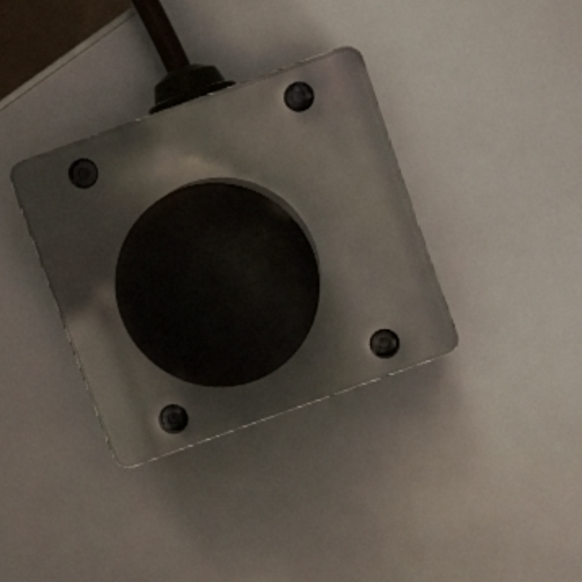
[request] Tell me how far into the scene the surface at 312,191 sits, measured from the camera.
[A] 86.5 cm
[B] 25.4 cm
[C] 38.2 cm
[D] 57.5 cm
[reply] B
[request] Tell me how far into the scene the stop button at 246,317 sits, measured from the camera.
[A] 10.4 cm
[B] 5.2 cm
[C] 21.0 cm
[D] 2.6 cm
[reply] C
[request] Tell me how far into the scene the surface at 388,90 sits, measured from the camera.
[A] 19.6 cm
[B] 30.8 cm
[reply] B
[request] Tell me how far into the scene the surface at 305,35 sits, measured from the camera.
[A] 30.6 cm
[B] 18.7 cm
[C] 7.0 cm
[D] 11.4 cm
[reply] A
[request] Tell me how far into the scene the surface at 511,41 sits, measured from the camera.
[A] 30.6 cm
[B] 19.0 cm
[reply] A
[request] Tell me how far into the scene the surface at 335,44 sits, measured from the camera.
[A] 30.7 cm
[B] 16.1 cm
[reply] A
